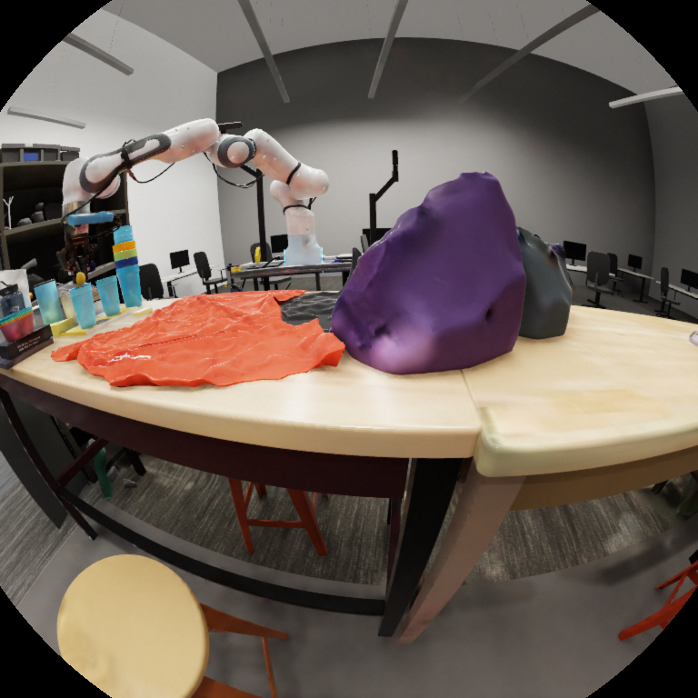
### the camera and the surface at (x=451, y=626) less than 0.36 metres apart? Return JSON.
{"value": false}

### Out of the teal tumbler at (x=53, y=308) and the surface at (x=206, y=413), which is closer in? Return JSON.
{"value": "surface at (x=206, y=413)"}

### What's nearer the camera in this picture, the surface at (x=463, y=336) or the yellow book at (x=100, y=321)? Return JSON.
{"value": "surface at (x=463, y=336)"}

